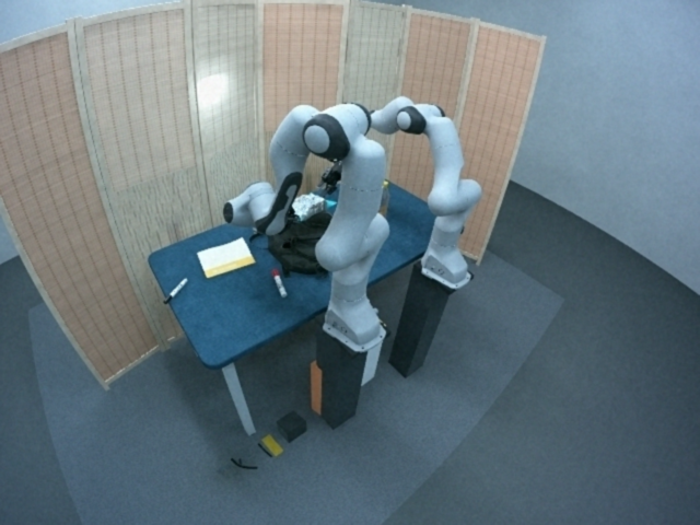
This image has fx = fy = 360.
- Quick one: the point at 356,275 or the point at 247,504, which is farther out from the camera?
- The point at 247,504.
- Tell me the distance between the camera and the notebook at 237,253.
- 4.8 feet.
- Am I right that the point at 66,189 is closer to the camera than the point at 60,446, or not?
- Yep.
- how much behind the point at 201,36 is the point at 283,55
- 1.3 feet.
